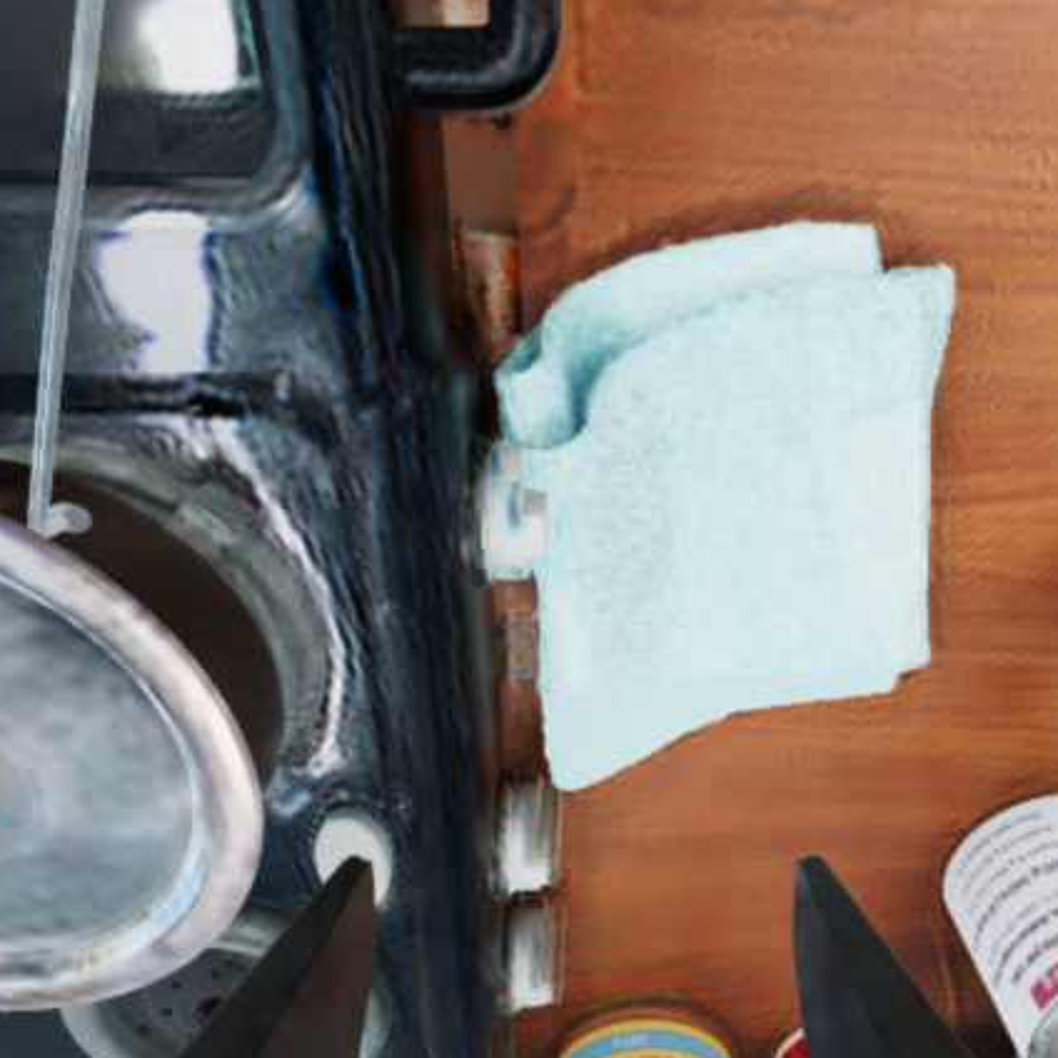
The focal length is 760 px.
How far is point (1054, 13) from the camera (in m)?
0.143
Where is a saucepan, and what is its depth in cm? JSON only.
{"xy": [228, 637], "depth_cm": 12.3}
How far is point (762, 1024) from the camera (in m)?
0.275
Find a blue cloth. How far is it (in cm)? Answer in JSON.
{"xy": [687, 492], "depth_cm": 17.6}
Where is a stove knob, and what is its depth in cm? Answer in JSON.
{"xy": [537, 914], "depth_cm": 22.3}
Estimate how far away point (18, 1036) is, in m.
0.205
